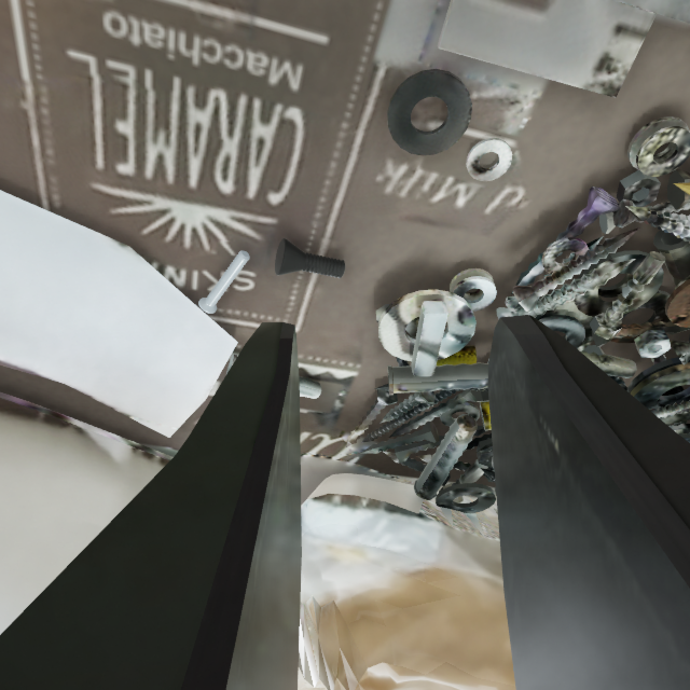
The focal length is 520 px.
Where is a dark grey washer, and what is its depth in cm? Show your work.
Location: (446, 132)
Edge pixels: (401, 84), (458, 141)
Apparent size = √((458 - 401)² + (141 - 84)²) = 81 px
True size ≈ 1.6 cm
Depth = focal length · true size / apparent size = 520 · 1.6 / 81 = 10.3 cm
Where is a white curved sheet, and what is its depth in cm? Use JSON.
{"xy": [49, 301], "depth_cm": 13.5}
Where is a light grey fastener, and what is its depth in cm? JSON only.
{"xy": [234, 270], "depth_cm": 12.7}
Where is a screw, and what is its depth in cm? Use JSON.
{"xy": [607, 274], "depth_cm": 11.7}
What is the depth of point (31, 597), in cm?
13.6
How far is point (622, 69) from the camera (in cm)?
8.6
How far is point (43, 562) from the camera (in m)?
0.14
